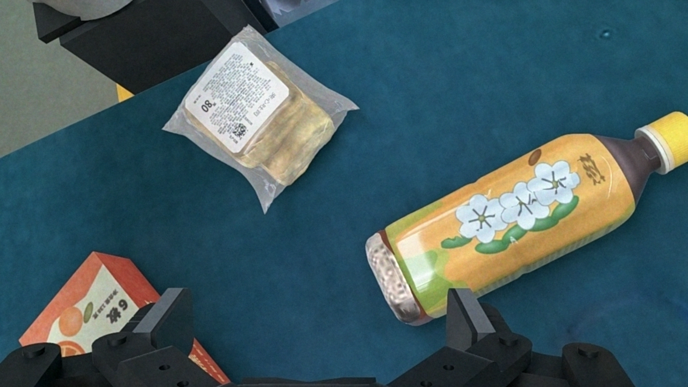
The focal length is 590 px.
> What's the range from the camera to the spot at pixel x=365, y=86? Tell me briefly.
The estimated depth of the spot at pixel x=365, y=86 from the camera is 46.0 cm.
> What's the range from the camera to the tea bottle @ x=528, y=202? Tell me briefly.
The estimated depth of the tea bottle @ x=528, y=202 from the camera is 33.8 cm.
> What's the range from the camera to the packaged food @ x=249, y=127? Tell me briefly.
The estimated depth of the packaged food @ x=249, y=127 from the camera is 42.2 cm.
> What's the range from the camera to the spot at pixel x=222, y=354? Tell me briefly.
The estimated depth of the spot at pixel x=222, y=354 from the camera is 43.5 cm.
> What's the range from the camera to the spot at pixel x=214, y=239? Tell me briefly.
The estimated depth of the spot at pixel x=214, y=239 from the camera is 46.3 cm.
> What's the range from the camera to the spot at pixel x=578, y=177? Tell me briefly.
The estimated depth of the spot at pixel x=578, y=177 from the camera is 33.4 cm.
